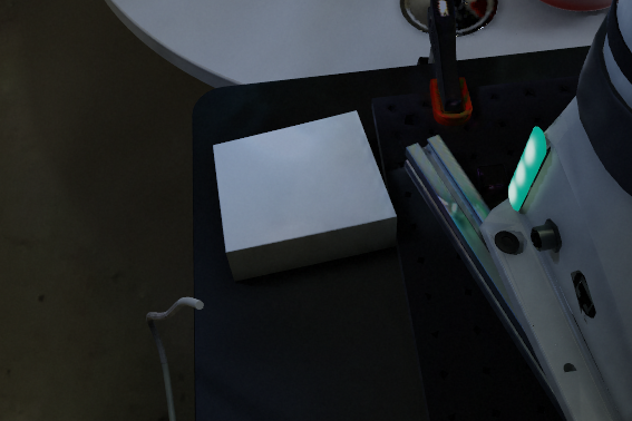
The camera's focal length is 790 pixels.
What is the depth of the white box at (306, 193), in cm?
51.7
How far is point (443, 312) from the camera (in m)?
0.488
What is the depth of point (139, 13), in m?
0.853
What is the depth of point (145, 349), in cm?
141.5
